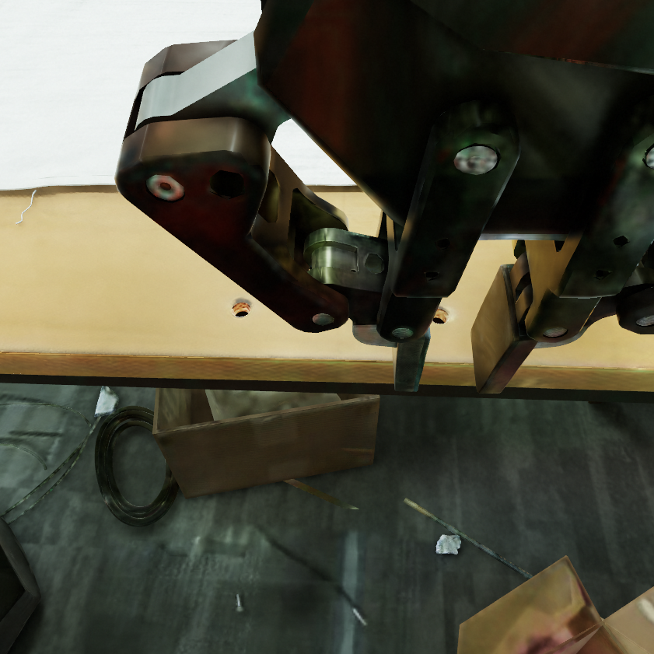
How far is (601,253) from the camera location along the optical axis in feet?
0.308

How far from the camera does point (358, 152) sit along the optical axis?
8.5cm

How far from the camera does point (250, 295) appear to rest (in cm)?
23.7

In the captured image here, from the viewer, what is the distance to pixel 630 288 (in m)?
0.121

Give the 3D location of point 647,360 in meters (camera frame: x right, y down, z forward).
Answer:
(0.121, 0.013, 0.214)

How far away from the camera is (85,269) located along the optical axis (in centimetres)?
24.8

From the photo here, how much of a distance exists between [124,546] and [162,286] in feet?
3.003

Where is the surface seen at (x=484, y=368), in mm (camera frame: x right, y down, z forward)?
(45, 12, 161)

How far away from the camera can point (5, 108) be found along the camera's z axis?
0.321 m

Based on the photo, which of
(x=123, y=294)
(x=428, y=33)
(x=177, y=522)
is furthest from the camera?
(x=177, y=522)

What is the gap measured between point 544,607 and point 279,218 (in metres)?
0.799

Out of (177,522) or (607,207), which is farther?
(177,522)

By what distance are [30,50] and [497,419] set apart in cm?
102.1

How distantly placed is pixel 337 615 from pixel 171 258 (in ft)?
2.800

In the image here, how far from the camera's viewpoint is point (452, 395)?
0.298m

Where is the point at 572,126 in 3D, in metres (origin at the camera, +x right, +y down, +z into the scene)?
(0.034, -0.028, 0.079)

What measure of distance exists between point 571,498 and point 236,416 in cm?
64.0

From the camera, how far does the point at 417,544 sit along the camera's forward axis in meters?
1.000

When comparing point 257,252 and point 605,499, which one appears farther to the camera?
point 605,499

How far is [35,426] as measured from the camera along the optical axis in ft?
3.797

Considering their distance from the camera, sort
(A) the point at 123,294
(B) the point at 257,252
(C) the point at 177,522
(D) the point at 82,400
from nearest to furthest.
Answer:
(B) the point at 257,252 → (A) the point at 123,294 → (C) the point at 177,522 → (D) the point at 82,400

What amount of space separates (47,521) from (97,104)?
37.08 inches

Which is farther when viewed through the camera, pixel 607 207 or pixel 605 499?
pixel 605 499
